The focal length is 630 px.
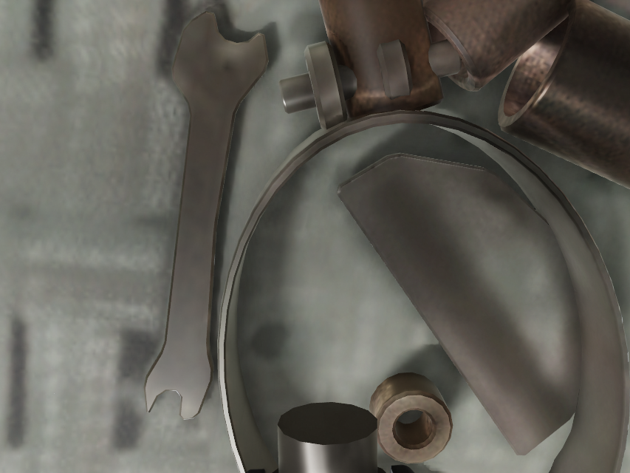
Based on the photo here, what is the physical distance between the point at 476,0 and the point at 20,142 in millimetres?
125

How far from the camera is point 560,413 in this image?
194 millimetres

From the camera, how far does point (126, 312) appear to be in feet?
0.606

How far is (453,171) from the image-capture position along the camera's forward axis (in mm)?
175

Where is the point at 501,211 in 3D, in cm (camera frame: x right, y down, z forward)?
(5.3, -0.7, 17.9)

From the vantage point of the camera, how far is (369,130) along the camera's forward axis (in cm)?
18.3

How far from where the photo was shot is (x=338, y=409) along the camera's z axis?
0.343ft

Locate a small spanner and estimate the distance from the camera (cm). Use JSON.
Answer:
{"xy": [200, 65], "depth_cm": 17.1}

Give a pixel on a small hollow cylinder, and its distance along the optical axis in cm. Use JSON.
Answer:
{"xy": [420, 432], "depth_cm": 18.7}

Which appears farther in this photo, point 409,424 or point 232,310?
point 409,424

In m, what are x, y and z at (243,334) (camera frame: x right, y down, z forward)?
(-0.021, 0.029, 0.188)

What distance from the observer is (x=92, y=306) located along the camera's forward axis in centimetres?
18.2

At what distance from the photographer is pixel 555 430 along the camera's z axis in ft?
0.639

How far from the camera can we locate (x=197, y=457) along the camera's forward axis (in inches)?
7.66

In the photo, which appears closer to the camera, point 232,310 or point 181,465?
point 232,310

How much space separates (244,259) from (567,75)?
10.0cm

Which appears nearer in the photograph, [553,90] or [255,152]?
[553,90]

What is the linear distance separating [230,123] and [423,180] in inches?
2.18

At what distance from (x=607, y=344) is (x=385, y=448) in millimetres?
69
